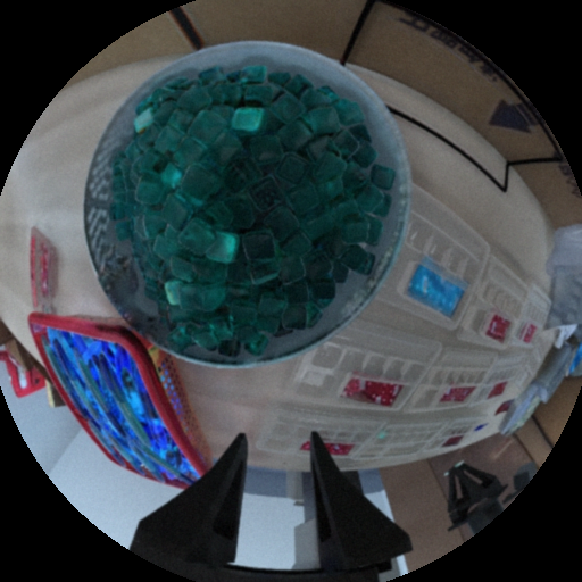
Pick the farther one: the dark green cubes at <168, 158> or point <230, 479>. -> The dark green cubes at <168, 158>.
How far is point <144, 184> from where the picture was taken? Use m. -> 0.084 m.
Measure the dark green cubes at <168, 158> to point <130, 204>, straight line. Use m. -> 0.081 m.
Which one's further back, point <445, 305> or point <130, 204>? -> Point <445, 305>.
